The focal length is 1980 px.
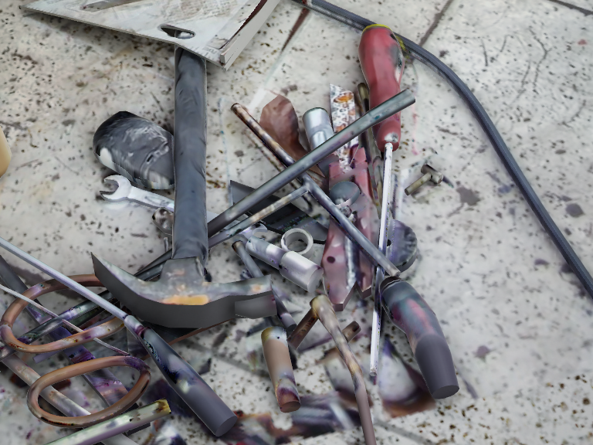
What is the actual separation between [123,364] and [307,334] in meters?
0.124

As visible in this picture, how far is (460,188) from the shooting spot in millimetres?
1390

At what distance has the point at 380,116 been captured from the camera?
1385 mm

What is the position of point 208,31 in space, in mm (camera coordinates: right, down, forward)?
(-65, -141, 1463)

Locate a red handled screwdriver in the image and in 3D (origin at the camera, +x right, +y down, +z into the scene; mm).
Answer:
(384, 71), at (63, -109, 1432)

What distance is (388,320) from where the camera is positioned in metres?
1.320

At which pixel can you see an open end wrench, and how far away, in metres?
(165, 202), 1.387 metres

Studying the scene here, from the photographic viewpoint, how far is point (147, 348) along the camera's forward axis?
50.33 inches

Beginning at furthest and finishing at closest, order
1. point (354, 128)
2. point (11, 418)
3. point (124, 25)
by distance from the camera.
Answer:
1. point (124, 25)
2. point (354, 128)
3. point (11, 418)

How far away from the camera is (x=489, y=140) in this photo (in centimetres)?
141.2

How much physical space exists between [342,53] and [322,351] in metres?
0.273

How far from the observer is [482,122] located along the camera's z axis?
55.87 inches

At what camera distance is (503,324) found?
51.76 inches

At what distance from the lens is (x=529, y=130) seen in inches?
56.00

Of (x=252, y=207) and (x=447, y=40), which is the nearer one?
(x=252, y=207)

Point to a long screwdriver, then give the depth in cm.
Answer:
[208, 402], 125.4 cm

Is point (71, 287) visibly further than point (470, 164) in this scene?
No

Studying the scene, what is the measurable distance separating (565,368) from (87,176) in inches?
14.48

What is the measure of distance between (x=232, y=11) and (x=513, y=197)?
0.857 feet

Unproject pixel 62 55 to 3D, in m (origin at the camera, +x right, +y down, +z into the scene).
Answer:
(-0.175, -0.125, 1.488)
